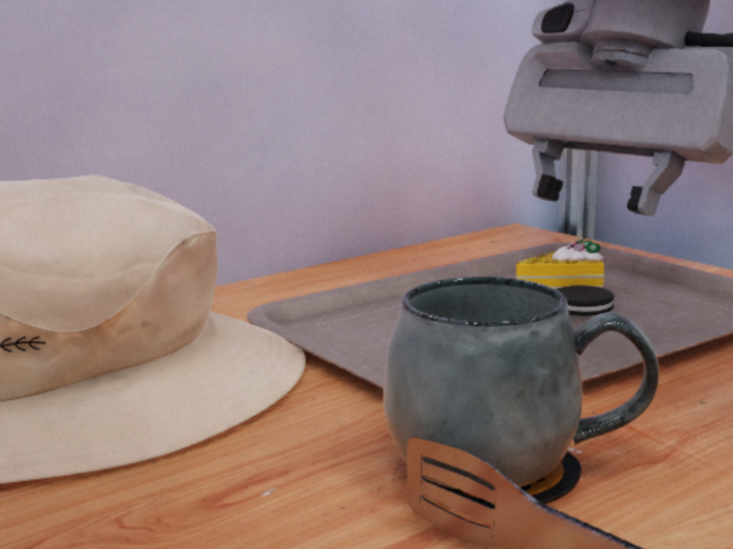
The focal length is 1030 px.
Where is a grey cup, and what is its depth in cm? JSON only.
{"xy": [480, 336], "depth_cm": 46.0}
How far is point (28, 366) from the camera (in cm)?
54.5
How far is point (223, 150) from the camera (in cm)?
83.3
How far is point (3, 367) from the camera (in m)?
0.539
